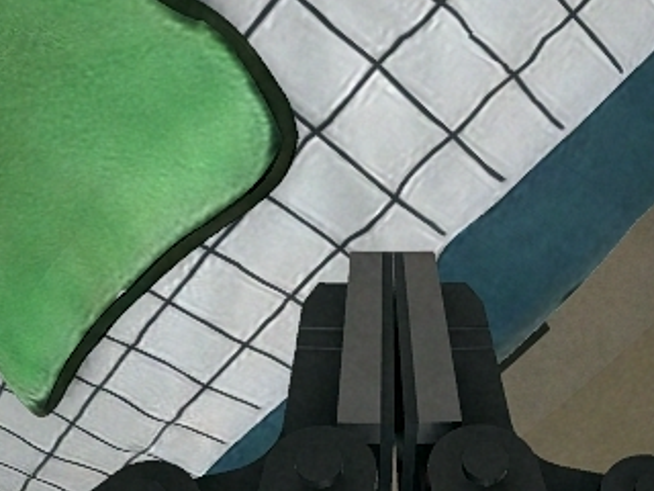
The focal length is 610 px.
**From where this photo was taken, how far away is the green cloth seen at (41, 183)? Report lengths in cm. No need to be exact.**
The camera is 23 cm from the green cloth seen at (41, 183).

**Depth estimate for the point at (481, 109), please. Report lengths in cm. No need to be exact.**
I'd say 25 cm.

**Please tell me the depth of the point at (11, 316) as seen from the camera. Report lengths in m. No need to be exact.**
I'd estimate 0.27 m.

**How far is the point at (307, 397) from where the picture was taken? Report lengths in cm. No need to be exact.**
Somewhere near 8 cm.

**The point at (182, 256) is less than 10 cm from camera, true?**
no

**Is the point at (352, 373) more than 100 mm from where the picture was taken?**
no

